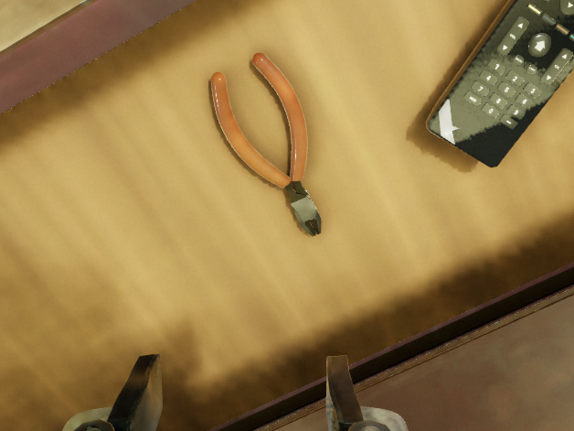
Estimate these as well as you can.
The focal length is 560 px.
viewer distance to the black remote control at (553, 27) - 31.4 cm
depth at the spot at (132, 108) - 34.1 cm
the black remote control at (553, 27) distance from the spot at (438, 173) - 11.0 cm
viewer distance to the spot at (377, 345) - 43.1 cm
